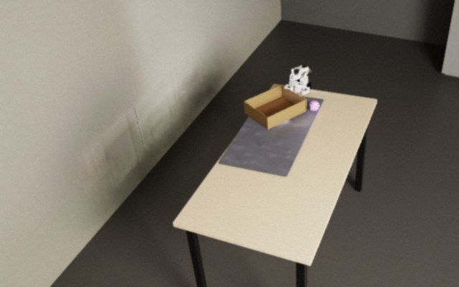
Edge to edge, the brown cardboard box seen at 267,113 spans 0.34m.
A straight line from the brown cardboard box seen at 267,113 to the desk mat seen at 260,148 would be 0.35m long.
Measured from the camera, the brown cardboard box seen at 267,113 is 3.15m away.
